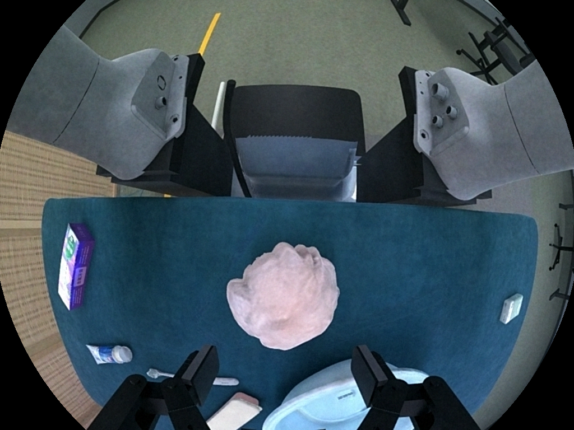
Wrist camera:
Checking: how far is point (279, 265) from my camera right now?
The distance between the lens and point (279, 265) is 175 millimetres.
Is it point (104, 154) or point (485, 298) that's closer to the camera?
Between point (104, 154) and point (485, 298), the one that comes first in depth is point (104, 154).
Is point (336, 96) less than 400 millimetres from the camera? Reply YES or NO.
NO
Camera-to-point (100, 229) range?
By my estimate, point (100, 229) is 252 millimetres from the camera.
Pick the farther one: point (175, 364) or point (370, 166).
Seen from the camera, of point (175, 364) and point (370, 166) the further one is point (370, 166).
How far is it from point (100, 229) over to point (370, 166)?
The Euclidean distance from point (100, 229) to point (370, 166) measures 585 millimetres.
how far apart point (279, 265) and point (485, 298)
The distance from point (279, 265) to point (485, 298) is 422 millimetres.
